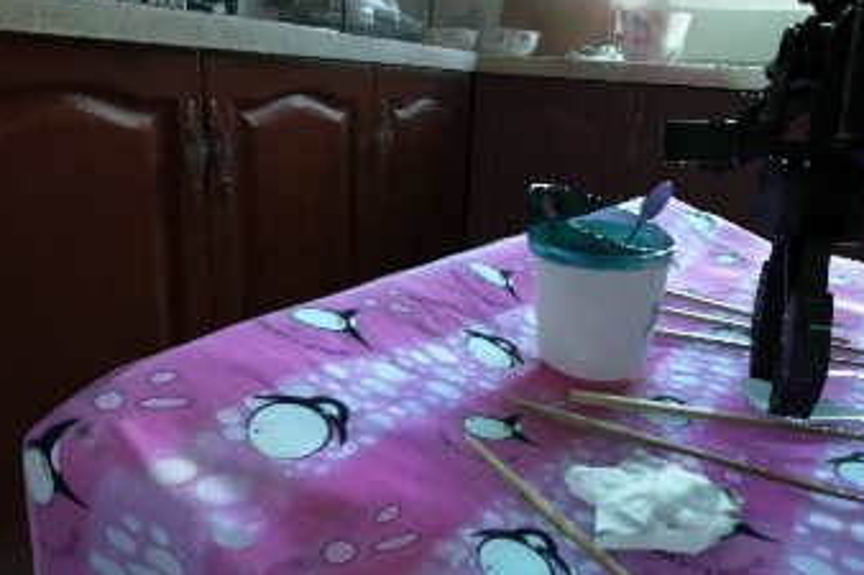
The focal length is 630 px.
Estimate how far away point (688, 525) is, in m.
0.326
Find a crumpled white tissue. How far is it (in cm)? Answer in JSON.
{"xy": [655, 517], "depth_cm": 33.1}
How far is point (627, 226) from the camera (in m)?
0.584
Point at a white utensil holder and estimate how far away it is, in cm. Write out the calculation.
Location: (576, 297)
Edges: (534, 273), (661, 305)
Size in pixels = √((661 − 534)² + (305 − 273)²) = 131 px
True size ≈ 10.8 cm
Depth = focal length × true size / size in pixels = 630 × 10.8 / 131 = 51.9 cm
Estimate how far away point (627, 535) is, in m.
0.322
